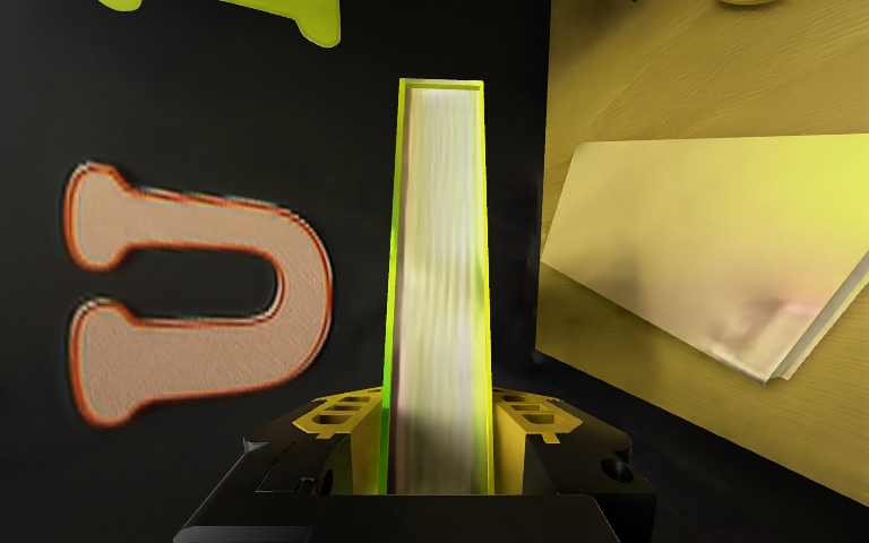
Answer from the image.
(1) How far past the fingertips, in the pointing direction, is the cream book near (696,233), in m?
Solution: around 0.129 m
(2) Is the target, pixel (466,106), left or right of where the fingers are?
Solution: right
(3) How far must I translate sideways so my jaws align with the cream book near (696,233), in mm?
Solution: right by 235 mm
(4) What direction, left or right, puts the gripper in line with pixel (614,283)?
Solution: right
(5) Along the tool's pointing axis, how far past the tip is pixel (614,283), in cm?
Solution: around 19.1 cm
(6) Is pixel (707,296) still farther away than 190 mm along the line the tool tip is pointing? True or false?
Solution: false
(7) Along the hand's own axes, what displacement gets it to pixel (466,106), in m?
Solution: right by 0.014 m, up by 0.134 m, forward by 0.015 m
